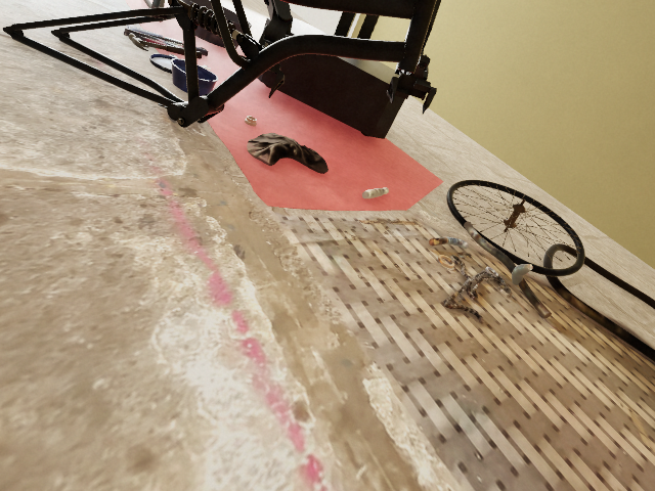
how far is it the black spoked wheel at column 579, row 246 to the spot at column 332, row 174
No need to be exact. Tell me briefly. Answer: It comes to 1.0 m.
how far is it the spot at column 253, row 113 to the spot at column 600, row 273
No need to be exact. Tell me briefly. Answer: It comes to 1.5 m.
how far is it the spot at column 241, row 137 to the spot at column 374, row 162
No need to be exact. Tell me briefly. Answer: It comes to 0.5 m.
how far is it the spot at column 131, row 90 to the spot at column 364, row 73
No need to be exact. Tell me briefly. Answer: It comes to 0.8 m.
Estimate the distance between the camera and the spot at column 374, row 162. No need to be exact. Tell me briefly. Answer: Somewhere near 1.4 m.
